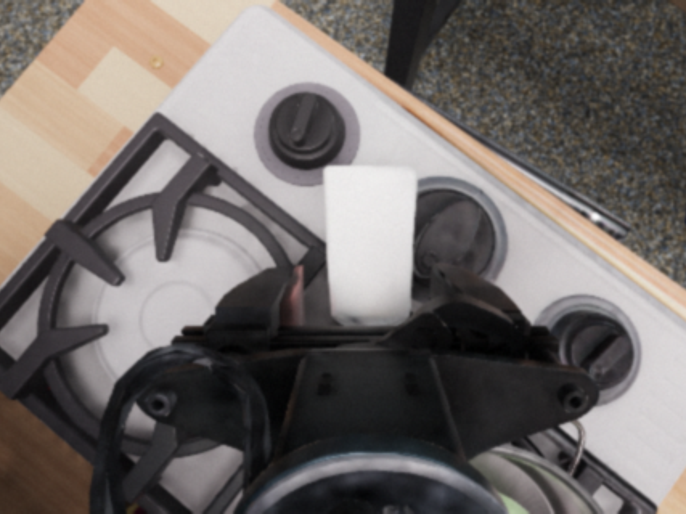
Query: Which lies at the greater depth: the stove knob at (304,143) or the white shaker bottle at (376,236)? Use a full sentence.
Result: Of the stove knob at (304,143) and the white shaker bottle at (376,236), the one sitting further away is the stove knob.
Query: The stove knob at (304,143) is how far from the white shaker bottle at (376,236) (m)? Roughly is fine. Use a full sentence.
Result: As the crow flies, the white shaker bottle at (376,236) to the stove knob at (304,143) is 0.06 m.
Query: Estimate how far from the lens pixel (498,217) is. (in m) Roughly is fine. Use a full sentence.
Result: Pixel (498,217) appears at a camera distance of 0.21 m.
Query: i need the depth for pixel (555,23)
(in m) Roughly is fine. Use a full sentence.
Result: The photo places pixel (555,23) at a depth of 0.78 m.
Query: How far off is pixel (685,342) from whoever took this picture (m)? Roughly is fine. Use a full sentence.
Result: Pixel (685,342) lies at roughly 0.20 m from the camera.
Query: Between pixel (267,0) and pixel (580,40), what's closest to the camera? Use a full sentence.
Result: Between pixel (267,0) and pixel (580,40), the one closer to the camera is pixel (267,0).
Query: Quick one: depth of pixel (349,201) (m)? Roughly is fine. Use a full sentence.
Result: From the look of it, pixel (349,201) is 0.17 m from the camera.
Query: what is distance between pixel (685,342) and pixel (484,399)
(in m) Roughly is fine. Use a full sentence.
Result: In the real scene, pixel (685,342) and pixel (484,399) are separated by 0.16 m, point to point.
